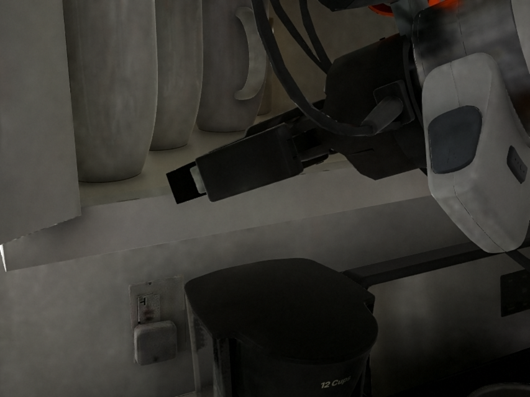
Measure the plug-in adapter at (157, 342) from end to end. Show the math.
Real span ≈ 5.8 cm
Edge pixels: (134, 346), (176, 339)
Apparent span = √((176 − 134)² + (346 − 339)²) = 43 px
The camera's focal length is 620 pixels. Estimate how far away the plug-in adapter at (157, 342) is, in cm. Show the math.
Distance = focal length × real span ÷ apparent span = 620 × 5.8 ÷ 43 = 83.6 cm
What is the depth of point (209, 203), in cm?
47.0
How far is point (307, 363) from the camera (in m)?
0.604
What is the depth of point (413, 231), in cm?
102.0
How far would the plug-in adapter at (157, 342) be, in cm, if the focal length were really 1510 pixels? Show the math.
Distance = focal length × real span ÷ apparent span = 1510 × 5.8 ÷ 43 = 203.7 cm
